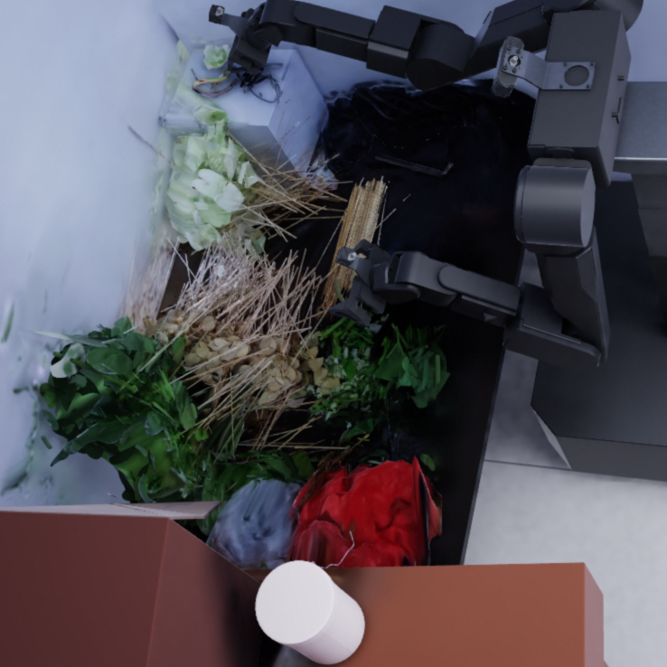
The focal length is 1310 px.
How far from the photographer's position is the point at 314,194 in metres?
2.68

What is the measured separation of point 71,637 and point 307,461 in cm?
71.8

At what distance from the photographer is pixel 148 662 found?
1.79m

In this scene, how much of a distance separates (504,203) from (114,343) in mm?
813

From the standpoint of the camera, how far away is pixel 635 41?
2.40 metres

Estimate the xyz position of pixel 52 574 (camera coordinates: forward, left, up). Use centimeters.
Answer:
(189.5, 40.1, -34.4)

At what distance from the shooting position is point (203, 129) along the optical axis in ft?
8.83

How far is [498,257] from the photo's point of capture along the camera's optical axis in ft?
8.35

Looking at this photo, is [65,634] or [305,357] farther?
[305,357]

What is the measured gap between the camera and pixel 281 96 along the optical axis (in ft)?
8.68

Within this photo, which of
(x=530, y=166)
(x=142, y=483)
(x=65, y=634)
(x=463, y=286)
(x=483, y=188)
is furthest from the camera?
(x=483, y=188)

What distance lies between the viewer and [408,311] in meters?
2.56

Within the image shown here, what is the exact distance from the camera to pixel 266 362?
253.0 centimetres

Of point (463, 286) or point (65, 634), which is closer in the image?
point (65, 634)

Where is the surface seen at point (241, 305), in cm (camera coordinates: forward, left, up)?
(265.8, 18.6, 5.6)

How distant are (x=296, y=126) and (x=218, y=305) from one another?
0.44 m

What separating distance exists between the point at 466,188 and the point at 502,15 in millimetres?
469
